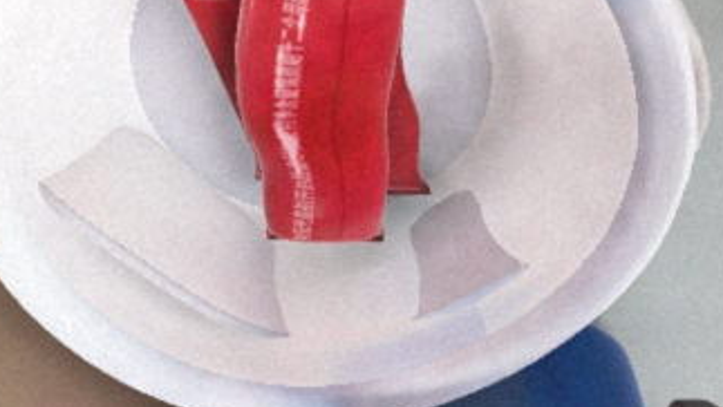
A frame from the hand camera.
**What's the spatial distance between the long red snack bar at (296, 128) and the white basin at (209, 251)?**
approx. 7.7 cm

**At what distance from the camera does the long red snack bar at (296, 128) appear?**
approx. 23.5 cm

**Compute the depth of the white basin at (209, 251) in camera coordinates.**
approx. 29.6 cm

**What's the spatial distance between pixel (424, 345) and pixel (289, 124)?**
approx. 8.9 cm

**Give me the range from the camera to pixel (484, 282).**
approx. 28.3 cm

**Tell me the distance from the viewpoint to pixel (124, 112).**
approx. 29.0 cm

